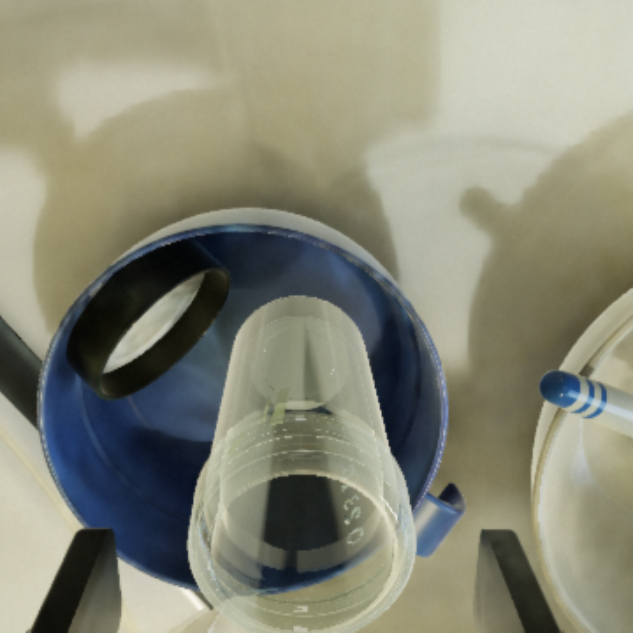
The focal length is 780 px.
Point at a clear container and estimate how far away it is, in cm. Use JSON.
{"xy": [301, 507], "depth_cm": 20.1}
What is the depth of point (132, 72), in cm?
22.5
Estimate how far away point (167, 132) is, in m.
0.230
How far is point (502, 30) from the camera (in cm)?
22.2
